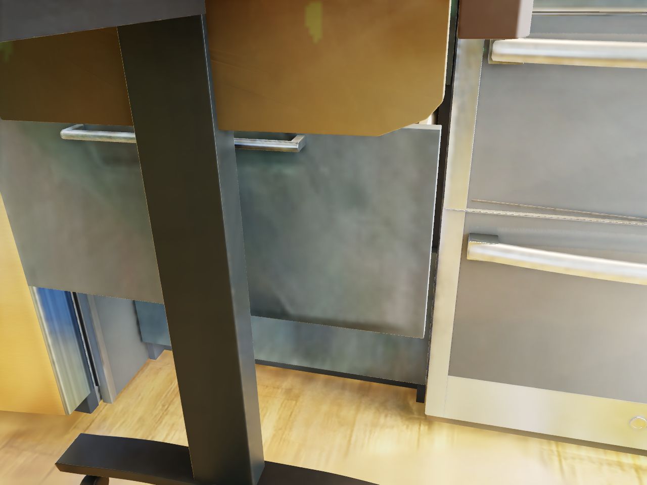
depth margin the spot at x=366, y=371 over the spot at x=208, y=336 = 45.0 cm
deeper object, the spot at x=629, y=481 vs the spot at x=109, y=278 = The spot at x=629, y=481
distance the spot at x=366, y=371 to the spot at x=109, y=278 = 57.3 cm
